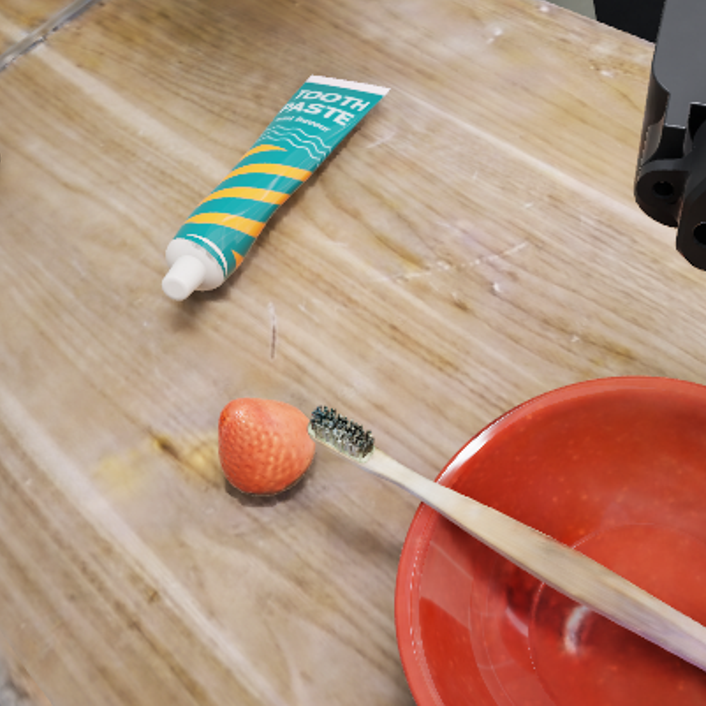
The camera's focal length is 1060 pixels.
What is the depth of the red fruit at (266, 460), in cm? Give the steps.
Real span: about 4.4 cm
Edges: (266, 399), (266, 496)
Apparent span = 496 - 399 = 97 px
Depth = focal length * real span / apparent span = 1060 * 4.4 / 97 = 48.1 cm
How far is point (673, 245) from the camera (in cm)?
52.1
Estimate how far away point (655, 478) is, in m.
0.426
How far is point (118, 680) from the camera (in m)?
0.446
